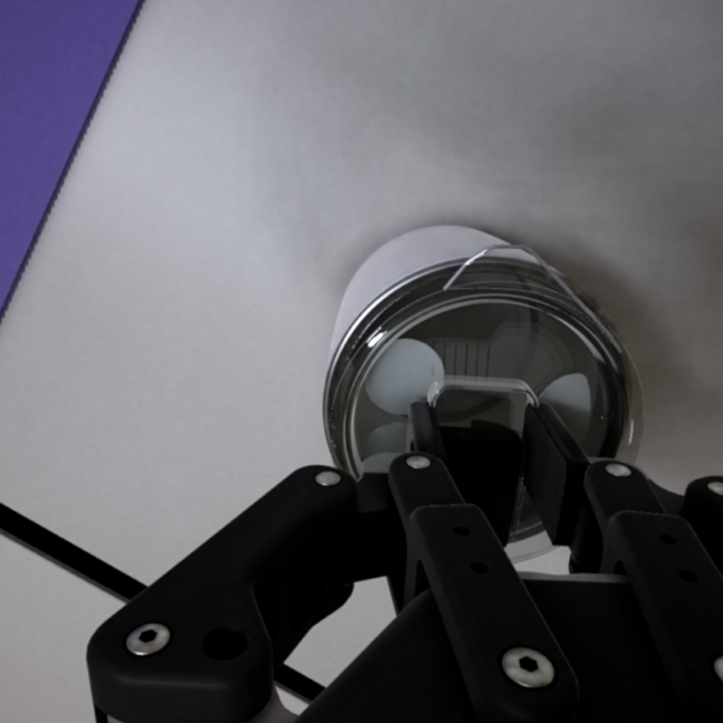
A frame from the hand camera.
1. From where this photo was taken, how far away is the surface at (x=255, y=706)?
7.6 cm
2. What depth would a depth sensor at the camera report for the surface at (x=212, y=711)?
7.4 cm
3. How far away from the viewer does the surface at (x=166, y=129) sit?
23.9 cm
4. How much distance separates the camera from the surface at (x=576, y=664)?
7.9 cm
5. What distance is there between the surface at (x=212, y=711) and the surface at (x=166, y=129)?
21.9 cm
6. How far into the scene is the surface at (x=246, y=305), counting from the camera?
26.1 cm
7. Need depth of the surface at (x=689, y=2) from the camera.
22.5 cm
